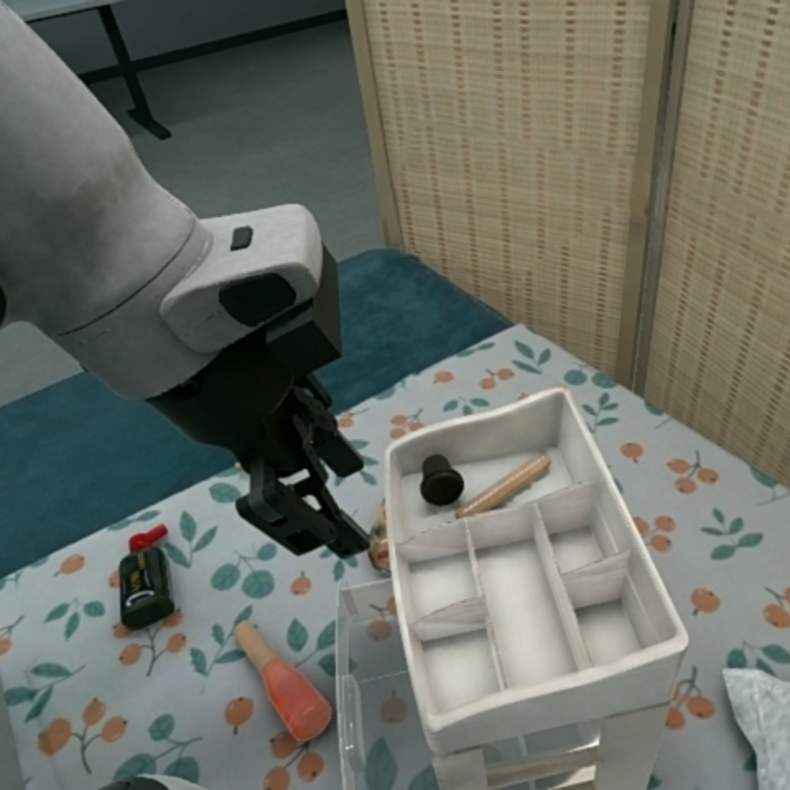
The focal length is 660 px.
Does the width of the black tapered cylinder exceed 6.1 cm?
nope

